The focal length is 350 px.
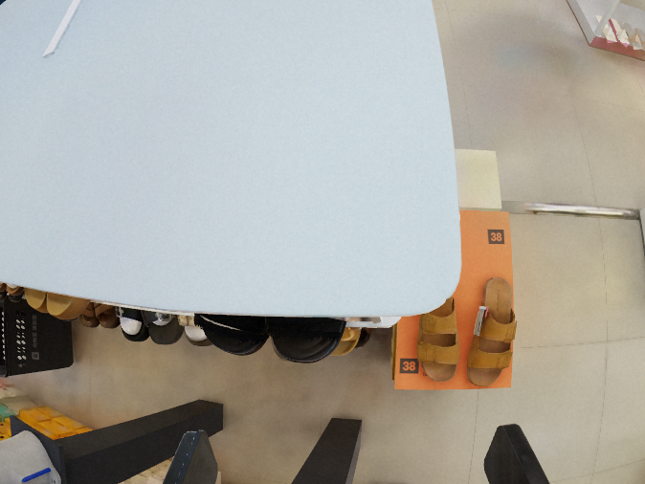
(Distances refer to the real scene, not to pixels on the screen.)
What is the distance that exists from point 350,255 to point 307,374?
1.25 m

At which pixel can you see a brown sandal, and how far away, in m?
[482, 370], 0.680 m

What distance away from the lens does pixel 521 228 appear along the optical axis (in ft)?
4.12

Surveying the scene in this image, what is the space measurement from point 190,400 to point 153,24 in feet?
4.82

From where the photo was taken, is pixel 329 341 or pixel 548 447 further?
pixel 548 447

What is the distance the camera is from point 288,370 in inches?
50.52

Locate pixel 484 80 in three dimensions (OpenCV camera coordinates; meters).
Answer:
(0.780, -0.785, 1.442)

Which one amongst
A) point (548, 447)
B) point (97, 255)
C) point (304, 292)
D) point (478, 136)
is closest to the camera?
point (304, 292)

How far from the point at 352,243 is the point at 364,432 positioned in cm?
128.0

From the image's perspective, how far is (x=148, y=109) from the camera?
0.16 m

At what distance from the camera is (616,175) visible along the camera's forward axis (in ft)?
3.99

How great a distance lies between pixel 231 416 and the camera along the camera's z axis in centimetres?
127.3

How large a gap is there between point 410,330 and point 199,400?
3.270 ft

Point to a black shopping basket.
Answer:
[44, 350]

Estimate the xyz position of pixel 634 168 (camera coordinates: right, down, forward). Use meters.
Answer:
(1.530, -0.364, 1.201)

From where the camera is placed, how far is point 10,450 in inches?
15.30

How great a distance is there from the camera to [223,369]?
132.6 centimetres

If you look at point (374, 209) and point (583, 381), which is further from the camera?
point (583, 381)

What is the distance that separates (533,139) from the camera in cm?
133.2
